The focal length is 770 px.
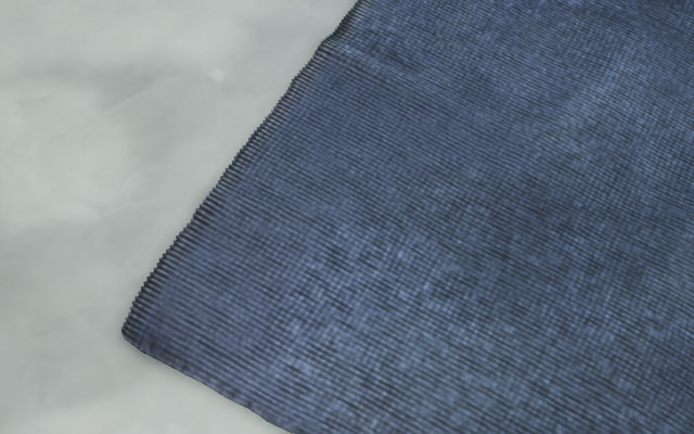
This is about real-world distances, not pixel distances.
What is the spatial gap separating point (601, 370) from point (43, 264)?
0.282 m

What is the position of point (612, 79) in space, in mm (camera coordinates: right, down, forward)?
(163, -85, 473)

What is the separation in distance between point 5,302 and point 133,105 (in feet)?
0.416

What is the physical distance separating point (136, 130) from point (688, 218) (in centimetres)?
31.1

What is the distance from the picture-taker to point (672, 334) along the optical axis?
0.398 metres

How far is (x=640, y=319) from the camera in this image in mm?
399

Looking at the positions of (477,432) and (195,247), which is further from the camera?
(195,247)

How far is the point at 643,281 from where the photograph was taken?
1.349 feet

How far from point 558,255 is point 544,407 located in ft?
0.274

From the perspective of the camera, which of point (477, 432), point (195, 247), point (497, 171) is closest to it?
point (477, 432)

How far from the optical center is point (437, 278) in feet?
1.309

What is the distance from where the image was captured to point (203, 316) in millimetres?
371

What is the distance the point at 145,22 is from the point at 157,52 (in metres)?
0.024

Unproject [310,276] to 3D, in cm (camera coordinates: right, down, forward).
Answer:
(-1.8, 3.0, 39.0)

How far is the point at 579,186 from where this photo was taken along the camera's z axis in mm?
434

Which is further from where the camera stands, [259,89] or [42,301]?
[259,89]

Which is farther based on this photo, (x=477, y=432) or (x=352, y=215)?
(x=352, y=215)

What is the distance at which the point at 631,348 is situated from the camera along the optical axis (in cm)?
39.1

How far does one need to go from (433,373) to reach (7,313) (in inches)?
8.12

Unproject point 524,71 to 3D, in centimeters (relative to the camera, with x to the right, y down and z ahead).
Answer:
(10.9, -8.9, 47.0)

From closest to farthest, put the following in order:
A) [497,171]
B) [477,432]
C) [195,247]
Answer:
[477,432] < [195,247] < [497,171]

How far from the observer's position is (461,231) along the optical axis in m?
0.414

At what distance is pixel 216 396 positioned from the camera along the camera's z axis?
359mm
